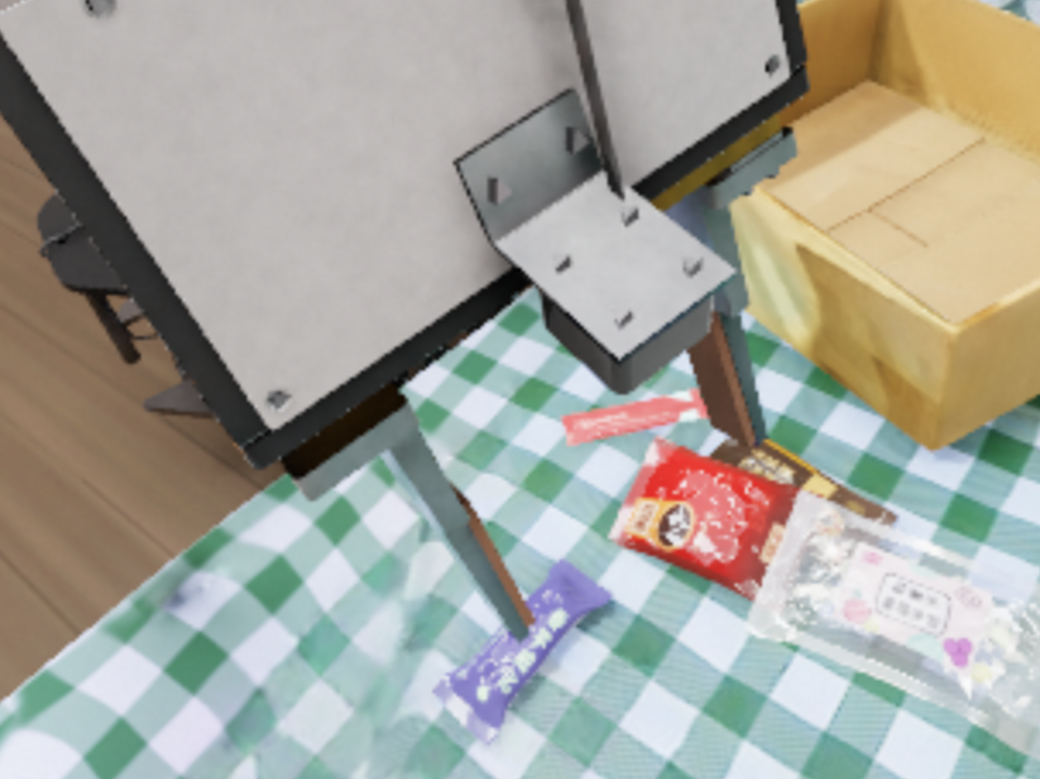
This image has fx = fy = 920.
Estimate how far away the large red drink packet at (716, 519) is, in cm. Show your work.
Real size ~ 9.3 cm
Edge pixels: (632, 484), (778, 545)
Size in pixels = sqrt((778 - 632)**2 + (545 - 484)**2) = 158 px
Depth = focal length * real size / size in pixels = 920 * 9.3 / 158 = 54.2 cm
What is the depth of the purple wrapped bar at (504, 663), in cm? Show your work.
Real size ~ 10.5 cm
Edge pixels: (460, 716), (580, 572)
Size in pixels = sqrt((580 - 460)**2 + (716 - 572)**2) = 187 px
Depth = focal length * real size / size in pixels = 920 * 10.5 / 187 = 51.7 cm
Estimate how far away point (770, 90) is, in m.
0.20
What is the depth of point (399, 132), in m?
0.15
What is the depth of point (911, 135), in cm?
75.3
